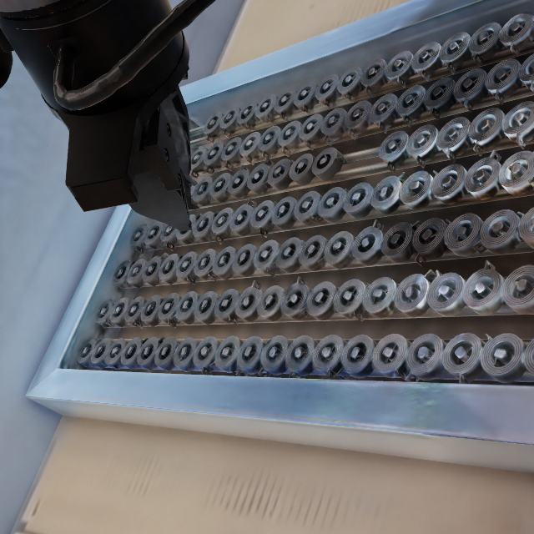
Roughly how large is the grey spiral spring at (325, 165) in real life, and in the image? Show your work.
True span ≈ 2.1 cm
Edges: (316, 175), (339, 152)
Apparent span = √((339 - 316)² + (175 - 152)²) = 33 px
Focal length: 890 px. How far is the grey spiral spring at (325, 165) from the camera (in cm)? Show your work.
Depth = focal length · true span / apparent span = 890 · 2.1 / 33 = 56.6 cm
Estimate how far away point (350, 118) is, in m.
0.579
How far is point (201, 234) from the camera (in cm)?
63.6
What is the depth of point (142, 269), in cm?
67.3
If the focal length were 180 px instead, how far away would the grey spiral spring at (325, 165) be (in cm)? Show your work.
Depth = focal length · true span / apparent span = 180 · 2.1 / 33 = 11.5 cm
